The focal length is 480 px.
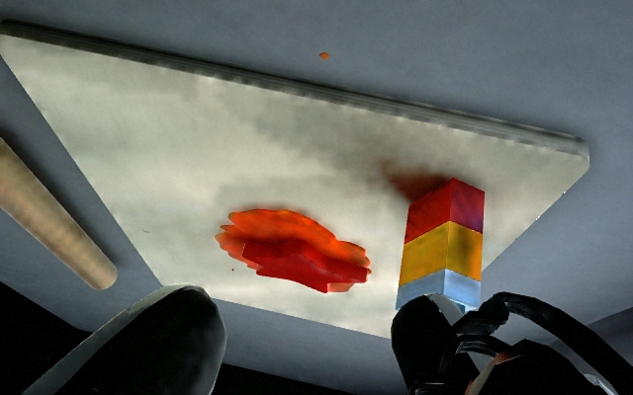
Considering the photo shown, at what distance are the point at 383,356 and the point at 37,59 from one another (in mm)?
458

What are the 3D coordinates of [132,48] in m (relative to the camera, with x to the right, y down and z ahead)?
(-0.067, -0.054, 0.174)

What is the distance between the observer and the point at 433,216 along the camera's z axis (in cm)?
19.3

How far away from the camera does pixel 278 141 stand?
196mm

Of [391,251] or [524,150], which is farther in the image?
[391,251]

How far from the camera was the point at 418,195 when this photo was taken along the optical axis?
20.8cm

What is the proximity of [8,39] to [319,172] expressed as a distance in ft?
0.419

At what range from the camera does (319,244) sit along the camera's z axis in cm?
26.8

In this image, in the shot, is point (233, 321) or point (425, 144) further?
point (233, 321)

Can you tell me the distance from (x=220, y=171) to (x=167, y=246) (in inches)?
5.23

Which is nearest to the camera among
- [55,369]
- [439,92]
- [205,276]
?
[55,369]

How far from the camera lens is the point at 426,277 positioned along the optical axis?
18.1cm

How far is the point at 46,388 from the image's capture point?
0.319ft

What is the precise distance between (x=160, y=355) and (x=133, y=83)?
11.6cm

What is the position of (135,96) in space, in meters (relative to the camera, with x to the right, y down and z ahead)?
(-0.071, -0.040, 0.190)

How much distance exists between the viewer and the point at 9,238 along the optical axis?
1.435ft

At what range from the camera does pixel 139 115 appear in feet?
0.659
